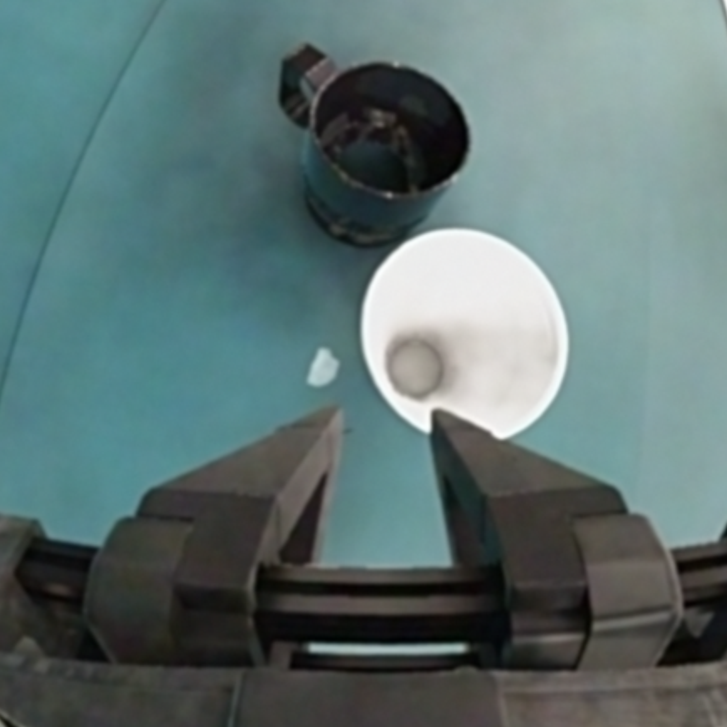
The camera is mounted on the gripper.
distance from the spot at pixel (144,376) to the black container at (416,134) - 18.2 centimetres
distance from the white cup at (443,300) to the spot at pixel (126,238) - 16.2 centimetres
distance from the spot at pixel (711,451) to the spot at pixel (511,292) - 19.3 centimetres
